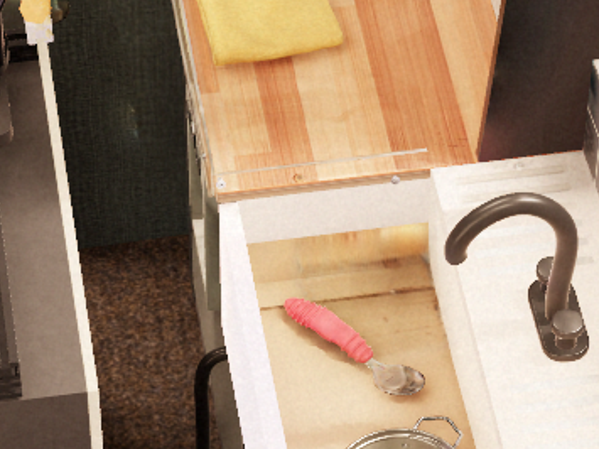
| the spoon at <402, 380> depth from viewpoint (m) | 2.24 |
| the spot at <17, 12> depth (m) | 2.41 |
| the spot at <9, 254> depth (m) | 2.25 |
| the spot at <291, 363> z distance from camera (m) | 2.25 |
